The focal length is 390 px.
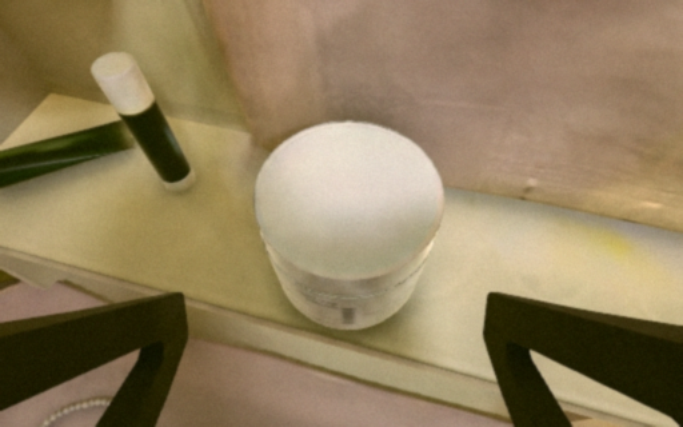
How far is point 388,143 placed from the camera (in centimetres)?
13.9

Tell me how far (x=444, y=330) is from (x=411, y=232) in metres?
0.062

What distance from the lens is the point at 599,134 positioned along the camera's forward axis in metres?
0.148

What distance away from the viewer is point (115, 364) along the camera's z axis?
0.243 metres

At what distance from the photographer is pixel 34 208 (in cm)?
19.4

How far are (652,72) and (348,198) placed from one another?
102 millimetres

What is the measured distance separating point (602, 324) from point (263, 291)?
133 mm

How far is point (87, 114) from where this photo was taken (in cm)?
22.8

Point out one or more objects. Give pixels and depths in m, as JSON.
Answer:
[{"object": "white cream jar", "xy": [378, 306], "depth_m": 0.136}, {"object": "dark green squeeze tube", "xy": [55, 159], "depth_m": 0.195}, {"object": "white pearl necklace", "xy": [82, 404], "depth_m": 0.228}]

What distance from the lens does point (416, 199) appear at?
0.415 ft

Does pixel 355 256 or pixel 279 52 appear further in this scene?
pixel 279 52

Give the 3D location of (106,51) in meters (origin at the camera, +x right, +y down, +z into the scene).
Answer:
(-0.118, -0.081, 0.197)

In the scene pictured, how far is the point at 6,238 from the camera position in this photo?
18.5cm

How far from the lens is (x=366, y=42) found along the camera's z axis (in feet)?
0.435

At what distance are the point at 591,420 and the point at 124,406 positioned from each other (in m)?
0.256

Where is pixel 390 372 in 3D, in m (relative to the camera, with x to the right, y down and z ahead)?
(0.031, 0.100, 0.246)

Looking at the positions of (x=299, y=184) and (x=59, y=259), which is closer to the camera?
(x=299, y=184)

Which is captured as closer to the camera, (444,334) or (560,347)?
(560,347)
